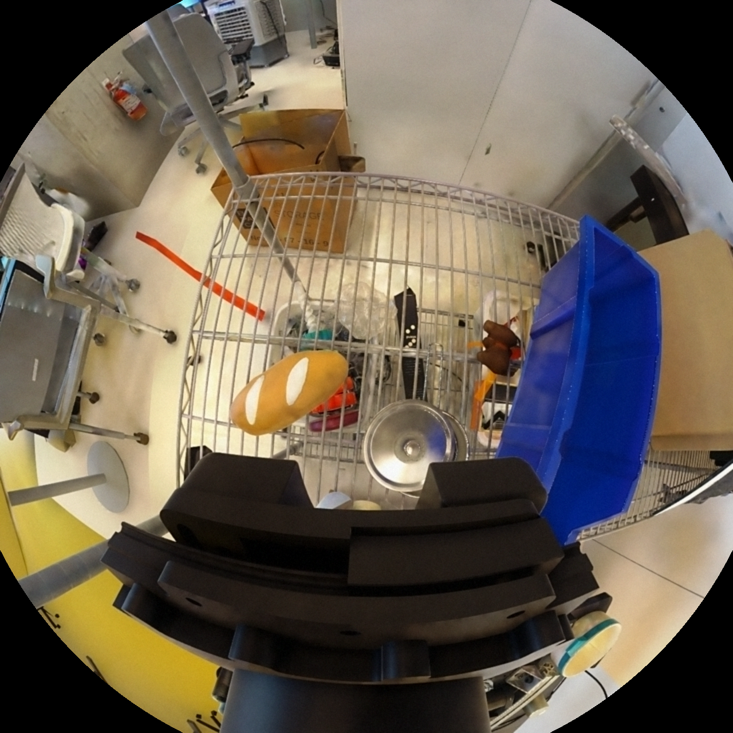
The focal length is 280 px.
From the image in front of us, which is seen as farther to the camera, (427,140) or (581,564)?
(427,140)

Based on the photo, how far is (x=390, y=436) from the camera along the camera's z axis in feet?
0.913

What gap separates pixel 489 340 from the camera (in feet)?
1.000

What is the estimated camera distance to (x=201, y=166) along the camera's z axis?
1.118 m

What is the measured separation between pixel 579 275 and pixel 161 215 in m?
1.831

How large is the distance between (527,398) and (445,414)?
9.7 centimetres

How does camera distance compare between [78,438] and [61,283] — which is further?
[78,438]

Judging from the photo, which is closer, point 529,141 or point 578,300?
point 578,300

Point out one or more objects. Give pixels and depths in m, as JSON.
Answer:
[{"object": "silver lid", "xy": [410, 425], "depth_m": 0.281}, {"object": "bread loaf toy", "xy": [266, 406], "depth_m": 0.262}, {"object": "brown plush toy", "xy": [492, 344], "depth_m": 0.305}, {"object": "white chair", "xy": [74, 241], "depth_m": 0.611}, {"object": "blue plastic bin", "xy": [577, 323], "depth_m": 0.197}]

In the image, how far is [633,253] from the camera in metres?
0.201

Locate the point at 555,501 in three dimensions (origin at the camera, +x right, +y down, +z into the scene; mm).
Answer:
(236, 168, 269)

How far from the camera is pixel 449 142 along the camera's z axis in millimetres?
791

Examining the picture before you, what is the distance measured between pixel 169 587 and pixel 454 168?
129.4 centimetres

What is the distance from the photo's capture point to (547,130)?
587 mm

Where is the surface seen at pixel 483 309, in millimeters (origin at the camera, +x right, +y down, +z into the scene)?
(347, -169, 776)

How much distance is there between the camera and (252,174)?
0.933 metres

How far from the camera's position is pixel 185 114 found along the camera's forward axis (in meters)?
0.781

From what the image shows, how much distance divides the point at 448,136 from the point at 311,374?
1.043m
